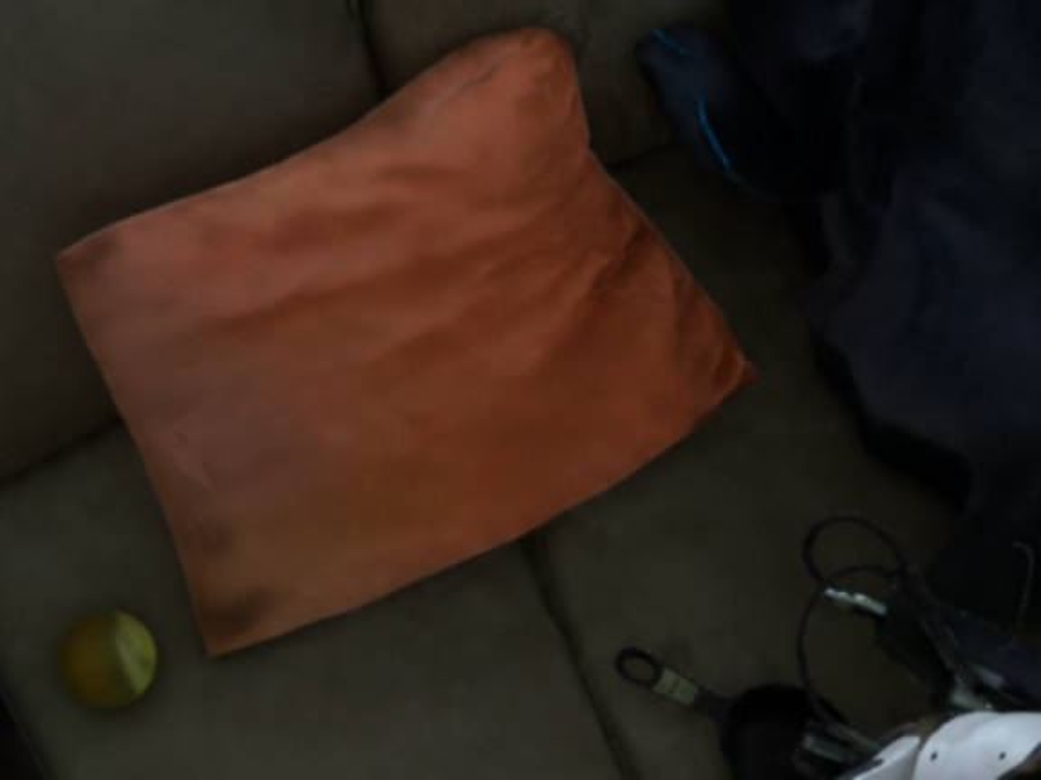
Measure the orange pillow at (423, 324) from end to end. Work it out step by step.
Actual size ≈ 36.4 cm
Edges: (146, 466), (643, 213)
Size in the image = sqrt((643 - 146)^2 + (466 - 213)^2) = 558 px
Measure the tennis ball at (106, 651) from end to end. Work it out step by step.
Actual size ≈ 6.4 cm
Edges: (106, 610), (106, 707)
Size in the image = 707 - 610 = 97 px
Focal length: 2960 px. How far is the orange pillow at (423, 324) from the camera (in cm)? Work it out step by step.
Distance = focal length * actual size / size in the image = 2960 * 36.4 / 558 = 193.1 cm
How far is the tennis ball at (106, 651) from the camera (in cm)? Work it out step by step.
Distance = focal length * actual size / size in the image = 2960 * 6.4 / 97 = 195.3 cm
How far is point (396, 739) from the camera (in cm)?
199.4
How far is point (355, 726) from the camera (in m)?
1.997
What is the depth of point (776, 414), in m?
2.051
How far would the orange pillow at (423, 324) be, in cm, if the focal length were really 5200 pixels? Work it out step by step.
Distance = focal length * actual size / size in the image = 5200 * 36.4 / 558 = 339.2 cm
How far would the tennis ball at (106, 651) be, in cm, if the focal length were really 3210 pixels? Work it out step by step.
Distance = focal length * actual size / size in the image = 3210 * 6.4 / 97 = 211.8 cm
